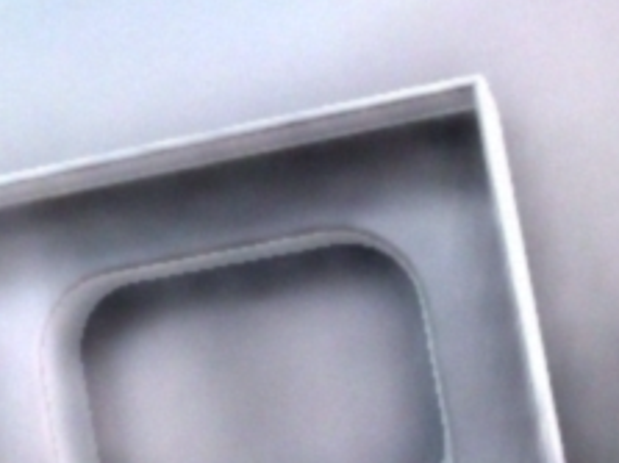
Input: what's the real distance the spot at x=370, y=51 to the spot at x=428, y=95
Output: 49 millimetres
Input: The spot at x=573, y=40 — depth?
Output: 194 millimetres
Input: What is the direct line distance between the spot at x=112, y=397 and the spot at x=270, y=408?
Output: 29 millimetres
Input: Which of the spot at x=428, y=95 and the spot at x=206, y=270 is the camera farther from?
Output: the spot at x=206, y=270
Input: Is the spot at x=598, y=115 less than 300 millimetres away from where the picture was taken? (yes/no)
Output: yes
